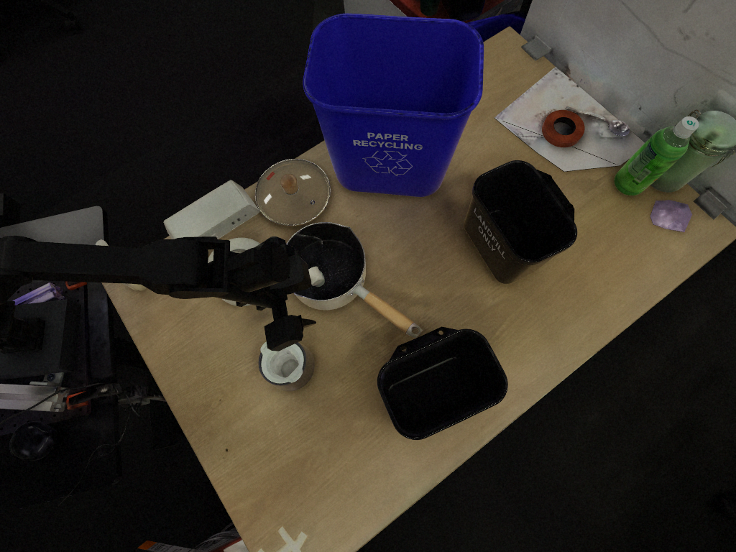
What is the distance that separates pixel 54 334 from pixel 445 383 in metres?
0.772

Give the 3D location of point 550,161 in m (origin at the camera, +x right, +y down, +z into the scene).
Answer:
(0.415, -0.261, 0.993)

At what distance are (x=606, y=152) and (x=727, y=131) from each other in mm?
223

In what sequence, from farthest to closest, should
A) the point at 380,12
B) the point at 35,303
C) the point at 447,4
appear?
the point at 380,12
the point at 447,4
the point at 35,303

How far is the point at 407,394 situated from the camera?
83.4 cm

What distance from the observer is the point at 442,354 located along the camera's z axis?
845mm

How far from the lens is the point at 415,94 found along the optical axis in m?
0.895

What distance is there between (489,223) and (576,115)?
1.465ft

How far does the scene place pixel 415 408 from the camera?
0.825 metres

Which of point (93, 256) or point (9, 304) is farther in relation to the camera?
point (9, 304)

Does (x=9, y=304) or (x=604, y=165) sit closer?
(x=9, y=304)

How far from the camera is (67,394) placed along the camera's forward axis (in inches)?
33.84

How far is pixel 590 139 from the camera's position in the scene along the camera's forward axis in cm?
100.9

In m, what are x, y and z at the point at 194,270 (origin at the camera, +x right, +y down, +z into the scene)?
(-0.225, -0.007, 0.565)

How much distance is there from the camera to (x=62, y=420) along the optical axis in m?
0.850

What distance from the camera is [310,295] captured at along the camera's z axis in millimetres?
902

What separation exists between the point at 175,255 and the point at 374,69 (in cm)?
53.7
